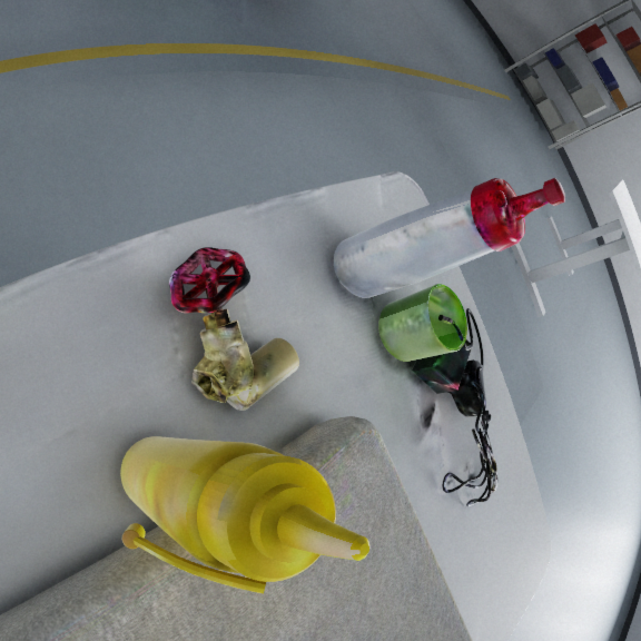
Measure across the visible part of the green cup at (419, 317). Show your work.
Actual size ≈ 5.6 cm
Endpoints: (410, 295), (435, 356)
Size in the image = √((435 - 410)² + (356 - 295)²) = 66 px
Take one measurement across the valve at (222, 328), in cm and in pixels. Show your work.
Actual size ≈ 9.8 cm
Endpoints: (184, 261), (261, 397)
Size in the image = √((261 - 184)² + (397 - 261)²) = 156 px
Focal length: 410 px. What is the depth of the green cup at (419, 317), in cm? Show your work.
Distance from the camera = focal length · actual size / size in the image = 410 · 5.6 / 66 = 34.8 cm
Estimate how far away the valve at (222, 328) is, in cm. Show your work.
Distance from the camera = focal length · actual size / size in the image = 410 · 9.8 / 156 = 25.8 cm
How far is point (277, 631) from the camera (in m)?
0.189
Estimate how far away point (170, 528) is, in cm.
11.9
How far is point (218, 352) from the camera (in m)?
0.239
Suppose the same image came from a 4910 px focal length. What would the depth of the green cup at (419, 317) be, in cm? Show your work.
Distance from the camera = focal length · actual size / size in the image = 4910 · 5.6 / 66 = 416.6 cm
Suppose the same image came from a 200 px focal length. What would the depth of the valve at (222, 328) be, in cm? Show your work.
Distance from the camera = focal length · actual size / size in the image = 200 · 9.8 / 156 = 12.6 cm
